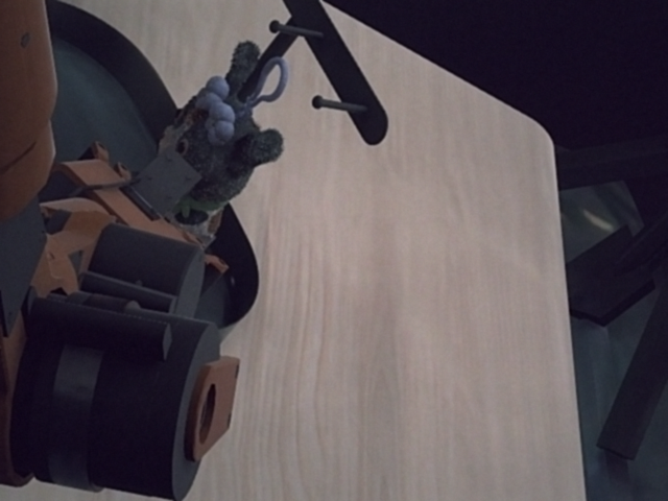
Question: Find the distance between the spot at pixel [260, 258] and the camera. Give it in m.
Answer: 1.44

Question: distance camera the spot at pixel [379, 451]
Give it in m.
Answer: 1.38

Question: Would you say the spot at pixel [452, 455] lies more than 2.1 m from where the camera is?
Answer: No.

